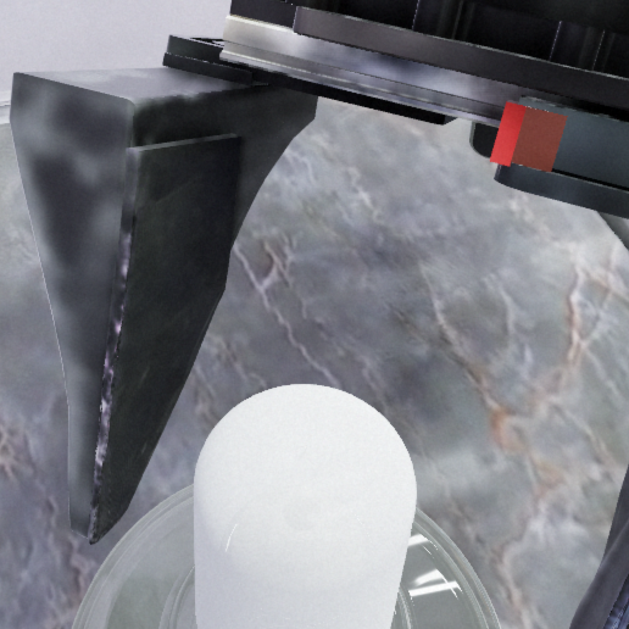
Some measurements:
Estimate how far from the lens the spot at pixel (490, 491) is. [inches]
Its depth is about 8.7 inches.

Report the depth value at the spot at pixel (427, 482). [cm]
It's roughly 22.1 centimeters from the lens.

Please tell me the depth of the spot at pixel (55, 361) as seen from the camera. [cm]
I'd estimate 24.0 centimeters.

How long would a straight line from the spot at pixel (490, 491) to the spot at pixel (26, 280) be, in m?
My estimate is 0.153 meters.

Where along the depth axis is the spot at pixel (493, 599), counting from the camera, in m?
0.201 meters.

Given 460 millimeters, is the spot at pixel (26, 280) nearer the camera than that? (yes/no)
Yes.

